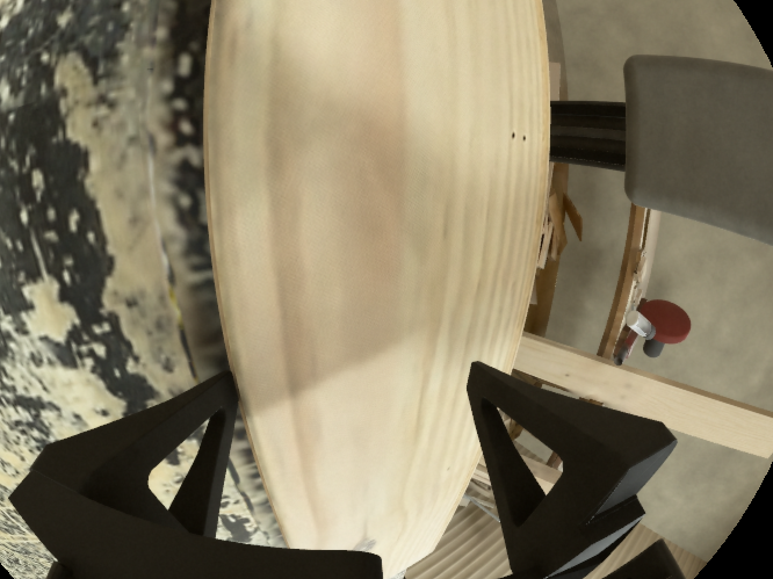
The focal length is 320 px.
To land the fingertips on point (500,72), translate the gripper 7.4 centimetres right, 12.5 centimetres up and 5.7 centimetres forward.
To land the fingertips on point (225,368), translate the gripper 5.1 centimetres left, 0.1 centimetres up and 0.6 centimetres forward.
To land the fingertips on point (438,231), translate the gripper 3.6 centimetres right, 4.9 centimetres up and 3.4 centimetres forward.
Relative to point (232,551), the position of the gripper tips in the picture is higher.
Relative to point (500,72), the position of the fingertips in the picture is lower.
